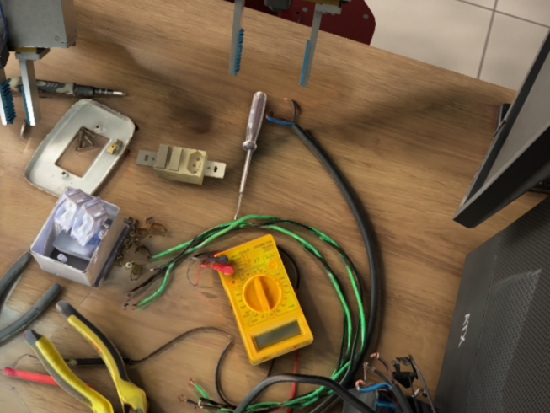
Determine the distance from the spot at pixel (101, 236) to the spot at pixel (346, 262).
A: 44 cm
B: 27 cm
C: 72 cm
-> B
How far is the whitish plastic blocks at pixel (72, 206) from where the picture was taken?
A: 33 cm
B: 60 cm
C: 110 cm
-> B
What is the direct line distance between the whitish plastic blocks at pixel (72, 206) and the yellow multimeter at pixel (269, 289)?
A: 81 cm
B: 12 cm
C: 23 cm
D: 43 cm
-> C
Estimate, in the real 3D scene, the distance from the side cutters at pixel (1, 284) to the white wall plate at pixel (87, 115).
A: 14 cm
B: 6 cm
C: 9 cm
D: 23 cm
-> D
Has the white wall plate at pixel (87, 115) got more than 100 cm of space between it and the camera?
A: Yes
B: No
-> B
